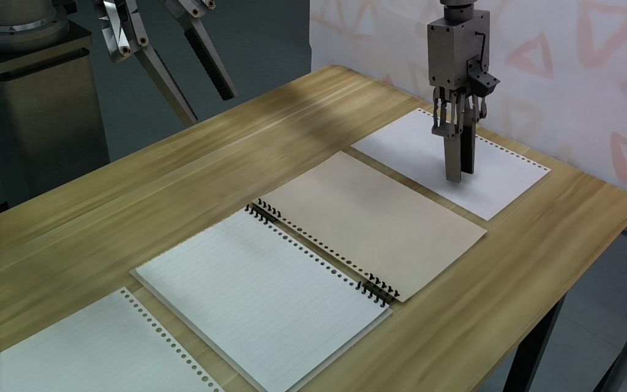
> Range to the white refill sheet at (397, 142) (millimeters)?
Somewhere near 1023 mm.
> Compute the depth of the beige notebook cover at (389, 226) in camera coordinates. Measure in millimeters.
Estimated at 858 mm.
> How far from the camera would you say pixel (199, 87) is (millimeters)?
Its depth is about 2693 mm.
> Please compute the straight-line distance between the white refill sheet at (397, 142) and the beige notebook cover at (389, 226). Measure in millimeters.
That's roughly 209 mm.
